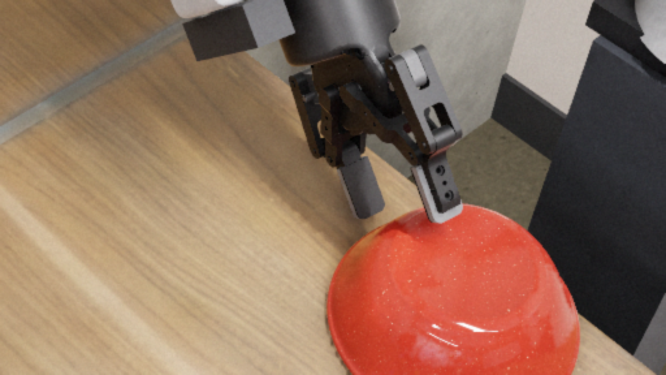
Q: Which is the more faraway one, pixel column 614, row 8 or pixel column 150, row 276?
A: Pixel column 614, row 8 is farther.
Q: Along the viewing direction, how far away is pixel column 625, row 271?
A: 1.115m from the camera.
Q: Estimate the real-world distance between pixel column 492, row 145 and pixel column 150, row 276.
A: About 1.382m, straight-line.
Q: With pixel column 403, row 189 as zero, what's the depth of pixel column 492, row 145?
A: Depth difference is 1.251m.
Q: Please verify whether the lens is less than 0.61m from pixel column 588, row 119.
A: no
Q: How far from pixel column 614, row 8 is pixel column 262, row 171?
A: I'd say 0.321m.
